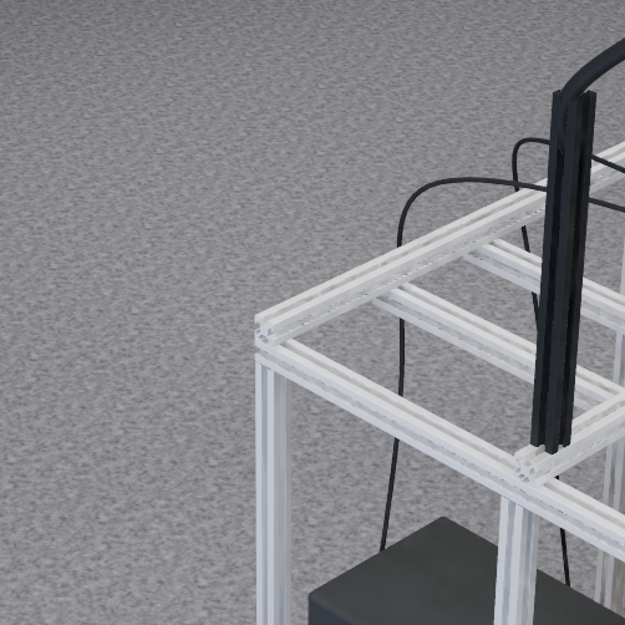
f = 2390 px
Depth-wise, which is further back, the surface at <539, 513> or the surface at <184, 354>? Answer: the surface at <184, 354>
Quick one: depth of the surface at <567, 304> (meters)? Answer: approximately 1.55 m
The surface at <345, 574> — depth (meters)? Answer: approximately 1.91 m
